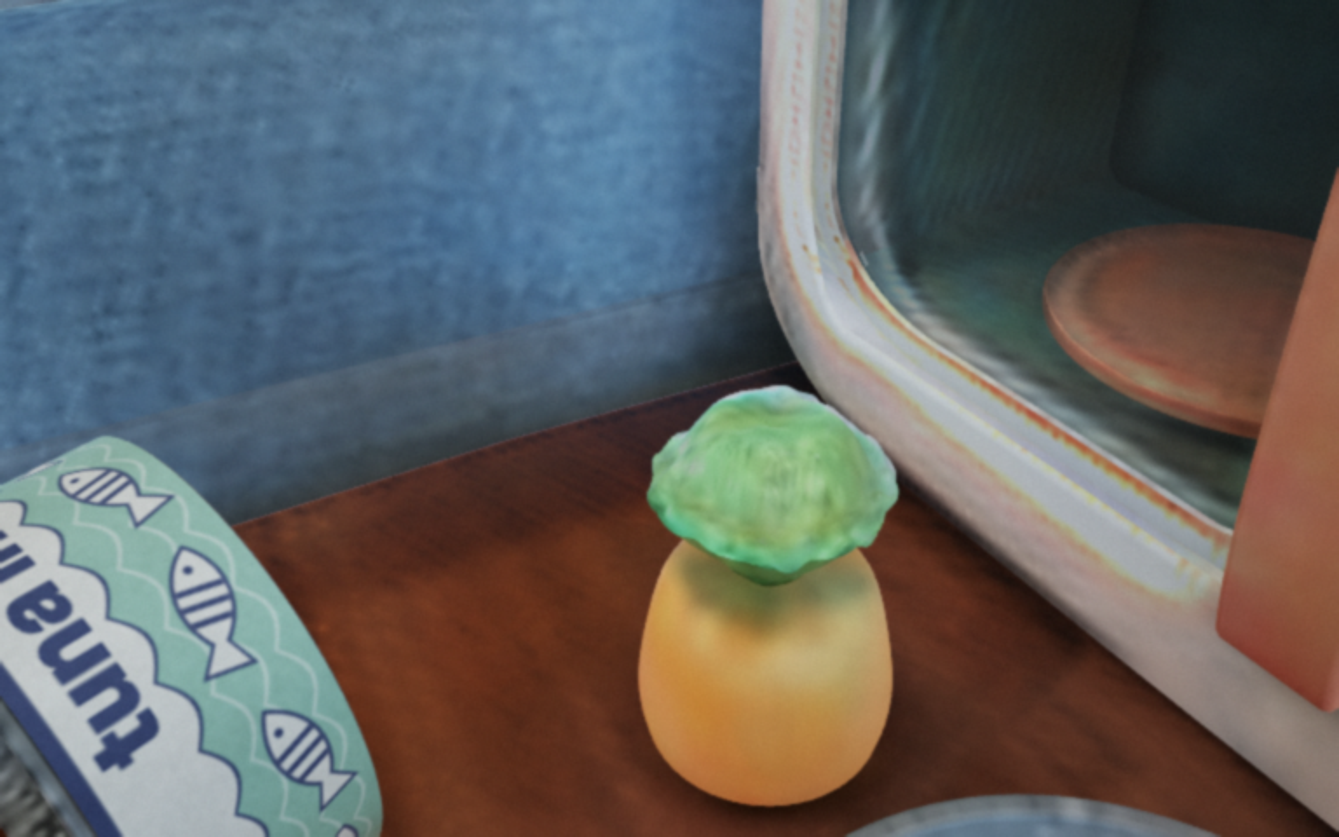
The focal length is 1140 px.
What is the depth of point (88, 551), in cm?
12.2
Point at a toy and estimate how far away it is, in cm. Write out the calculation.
Location: (736, 668)
Edges: (761, 805), (773, 385)
Size in the image = √((773 − 761)² + (805 − 385)²) = 420 px
Actual size ≈ 6.1 cm
Distance = focal length × actual size ÷ size in the image = 1140 × 6.1 ÷ 420 = 16.6 cm
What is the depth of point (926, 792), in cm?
17.1
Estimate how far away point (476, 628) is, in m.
0.201
